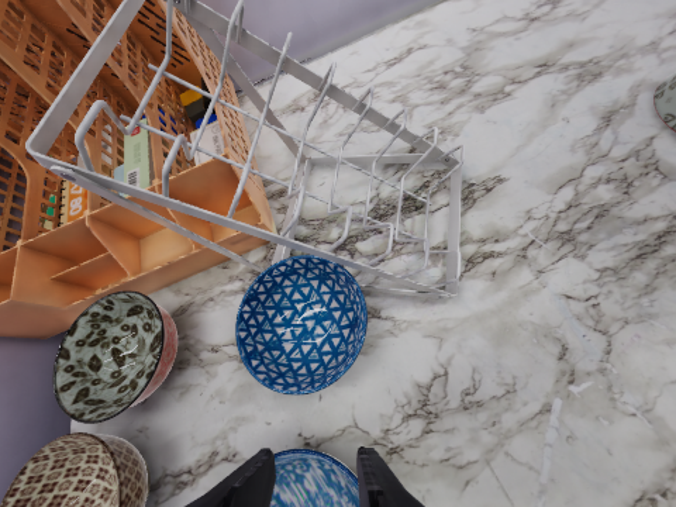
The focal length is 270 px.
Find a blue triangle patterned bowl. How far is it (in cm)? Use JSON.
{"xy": [321, 304], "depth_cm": 28.1}
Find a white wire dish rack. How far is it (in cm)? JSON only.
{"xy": [106, 41], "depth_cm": 16.8}
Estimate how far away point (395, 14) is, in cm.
46.5
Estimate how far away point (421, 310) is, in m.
0.272
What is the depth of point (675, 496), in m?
0.194
